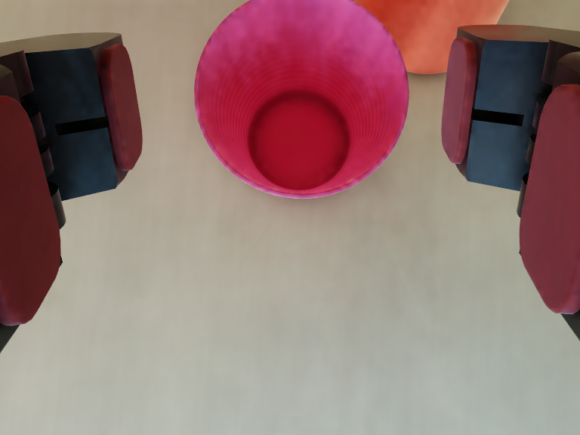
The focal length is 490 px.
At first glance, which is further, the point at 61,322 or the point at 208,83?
the point at 61,322

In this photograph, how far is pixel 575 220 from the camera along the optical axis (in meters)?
0.070

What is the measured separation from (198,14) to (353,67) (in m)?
0.101

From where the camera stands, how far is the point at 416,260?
0.252m

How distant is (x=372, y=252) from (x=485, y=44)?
0.474ft

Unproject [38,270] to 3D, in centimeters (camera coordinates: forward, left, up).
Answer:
(8.5, 4.3, -0.9)

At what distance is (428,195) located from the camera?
254mm

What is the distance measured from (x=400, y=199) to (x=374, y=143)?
0.064m

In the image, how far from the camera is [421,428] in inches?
9.69

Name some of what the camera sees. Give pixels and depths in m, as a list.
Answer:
- pinkish-red plastic cup (268, 81): 0.234 m

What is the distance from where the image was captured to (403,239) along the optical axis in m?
0.253

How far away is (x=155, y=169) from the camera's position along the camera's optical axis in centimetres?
25.6

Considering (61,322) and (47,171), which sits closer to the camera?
(47,171)

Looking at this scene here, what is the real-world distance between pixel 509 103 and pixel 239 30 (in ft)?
0.345

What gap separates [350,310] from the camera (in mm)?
250

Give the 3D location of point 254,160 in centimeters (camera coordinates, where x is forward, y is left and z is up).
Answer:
(25.1, 1.8, 2.9)

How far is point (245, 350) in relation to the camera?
0.817 feet

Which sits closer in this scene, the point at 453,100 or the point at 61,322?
the point at 453,100
